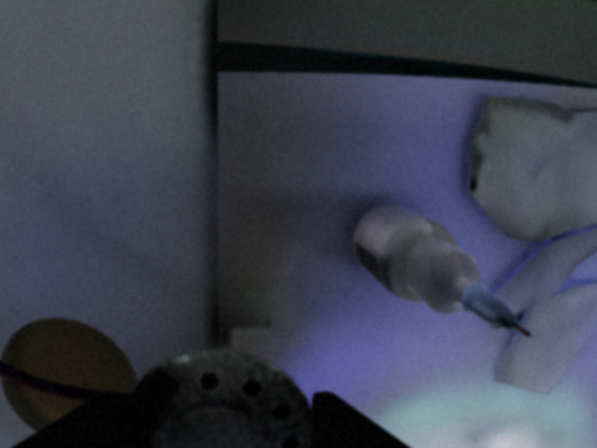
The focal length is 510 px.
From where the picture was taken, the crumpled tissue at pixel (535, 182) is about 8.3 inches away.
From where the picture was taken, the grey round speaker at pixel (217, 407) is about 2.8 inches away.
From where the picture was taken, pixel (183, 288) is about 4.0 inches away.
From where the picture was taken, pixel (119, 128) is about 3.7 inches away.
From where the picture was taken, pixel (425, 428) is about 9.2 inches away.
From where the picture was taken, pixel (22, 58) is about 3.5 inches away.
Taking depth into account, pixel (206, 188) and the crumpled tissue at pixel (535, 182) are 6.6 inches apart.
